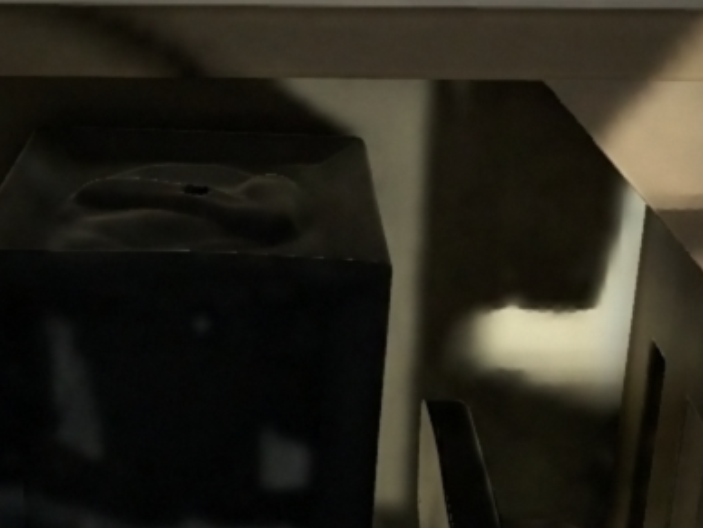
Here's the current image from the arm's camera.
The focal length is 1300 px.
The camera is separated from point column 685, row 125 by 16 cm.
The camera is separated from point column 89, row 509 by 17 cm.
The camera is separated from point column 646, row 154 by 16 cm.
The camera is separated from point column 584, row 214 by 22 cm.
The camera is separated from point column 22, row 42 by 15 cm.
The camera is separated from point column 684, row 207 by 17 cm.
